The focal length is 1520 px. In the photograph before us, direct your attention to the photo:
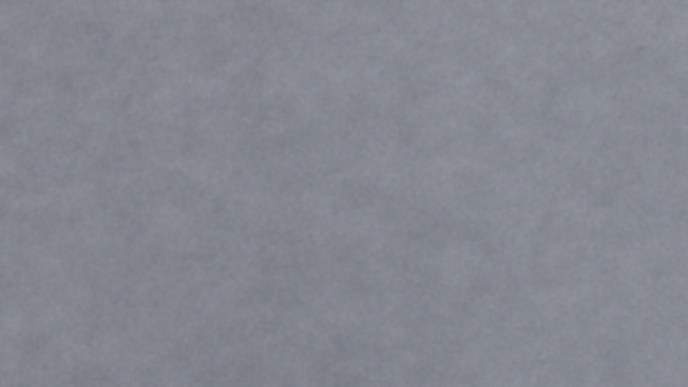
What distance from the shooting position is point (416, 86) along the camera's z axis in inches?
5.88

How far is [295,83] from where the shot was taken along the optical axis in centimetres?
15.1

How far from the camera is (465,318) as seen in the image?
0.137 meters

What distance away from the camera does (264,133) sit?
148mm

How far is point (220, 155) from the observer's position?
147mm

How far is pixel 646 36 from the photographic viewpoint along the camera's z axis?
0.494 ft

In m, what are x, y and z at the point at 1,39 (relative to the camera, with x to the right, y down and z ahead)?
(-0.034, -0.015, 0.156)

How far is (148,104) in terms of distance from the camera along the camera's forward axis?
0.151 metres

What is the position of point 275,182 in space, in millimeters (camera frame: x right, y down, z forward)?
(-6, -1, 145)

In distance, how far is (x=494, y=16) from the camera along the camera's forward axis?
0.153 meters

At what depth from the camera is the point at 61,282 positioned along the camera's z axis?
0.142 metres

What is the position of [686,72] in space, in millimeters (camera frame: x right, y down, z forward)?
(34, -12, 148)
